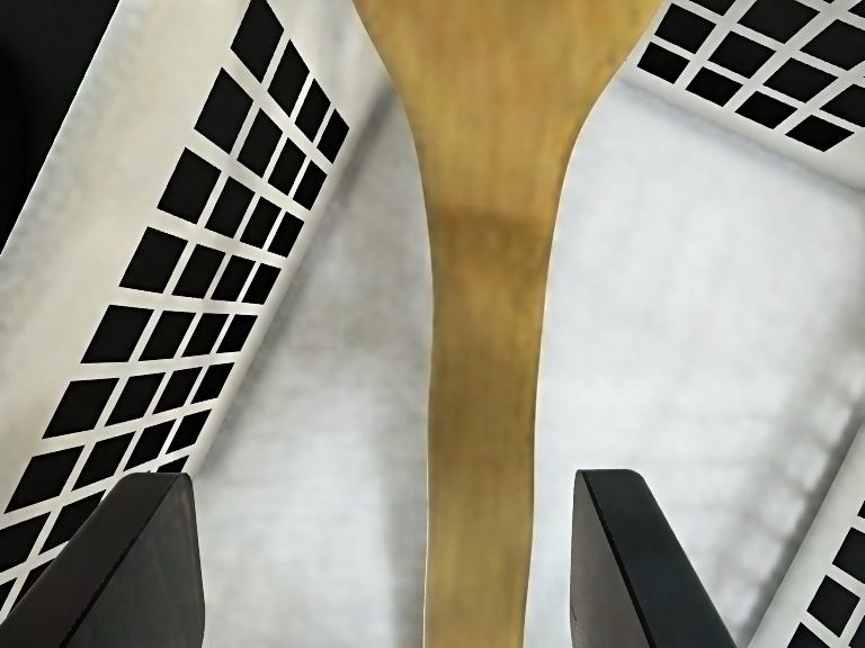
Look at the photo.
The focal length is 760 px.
Prompt: how much further does the gripper need to advance to be level with the white plastic basket at x=355, y=416
I need it in millimeters.
Response: 127 millimeters

Prompt: I'm trying to aim at the wooden spatula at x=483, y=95 — tell me the sideways and up/down shift. I need it in millimeters.
Response: right 13 millimeters, up 48 millimeters

Prompt: does the gripper need to shift right to line up with the white plastic basket at x=355, y=416
Reply YES or NO.
Response: NO

Prompt: wrist cam: pixel x=706, y=118 above or below the jaws' center line, how far
I need it in millimeters.
Response: up 43 millimeters

Prompt: Q: in the gripper frame, how should the end effector translate to align with pixel x=8, y=383? I need it in millimeters.
Response: left 59 millimeters, up 6 millimeters

